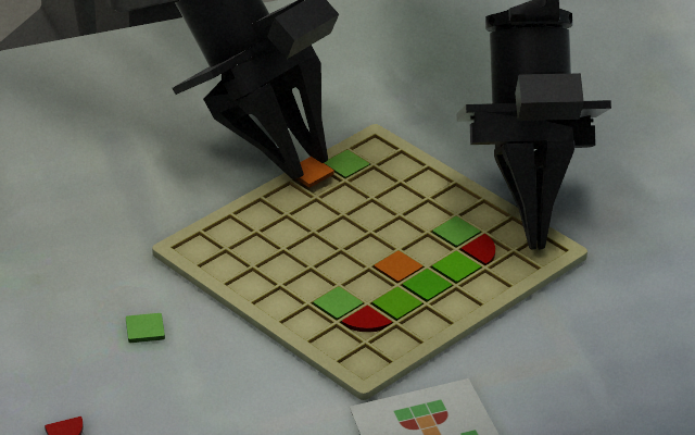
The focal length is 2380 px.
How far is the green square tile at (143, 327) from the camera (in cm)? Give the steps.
True span ≈ 2.5 cm
Endpoints: (127, 329), (163, 326)
Span in pixels = sqrt((163 - 127)^2 + (329 - 326)^2) = 36 px
Depth = focal length * true span / span in pixels = 2380 * 2.5 / 36 = 165.3 cm
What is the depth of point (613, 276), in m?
1.680
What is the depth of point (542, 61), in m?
1.670
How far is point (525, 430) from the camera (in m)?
1.552
